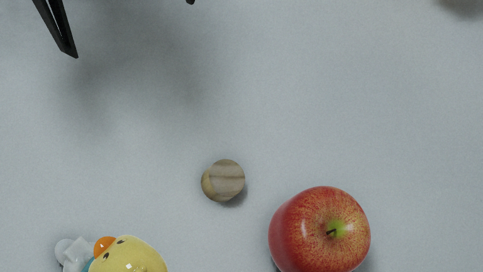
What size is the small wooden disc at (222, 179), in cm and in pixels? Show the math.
Physical size ≈ 3.7 cm
Endpoints: (204, 193), (241, 167)
Size in the image = √((241 - 204)² + (193 - 167)²) = 45 px
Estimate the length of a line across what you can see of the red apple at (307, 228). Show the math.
Physical size ≈ 8.2 cm
Endpoints: (267, 228), (370, 228)
Size in the image = 370 - 267 = 103 px
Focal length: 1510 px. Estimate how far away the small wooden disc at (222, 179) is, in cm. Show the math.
Depth = focal length · physical size / size in the image = 1510 · 3.7 / 45 = 124.2 cm
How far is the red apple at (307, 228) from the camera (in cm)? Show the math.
Depth = focal length · physical size / size in the image = 1510 · 8.2 / 103 = 120.2 cm
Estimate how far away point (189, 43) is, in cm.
125.9
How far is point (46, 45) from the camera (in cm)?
121.8
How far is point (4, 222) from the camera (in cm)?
116.9
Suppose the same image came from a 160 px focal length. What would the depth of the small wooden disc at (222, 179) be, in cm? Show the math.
Depth = focal length · physical size / size in the image = 160 · 3.7 / 45 = 13.2 cm
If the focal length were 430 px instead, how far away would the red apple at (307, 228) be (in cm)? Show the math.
Depth = focal length · physical size / size in the image = 430 · 8.2 / 103 = 34.2 cm
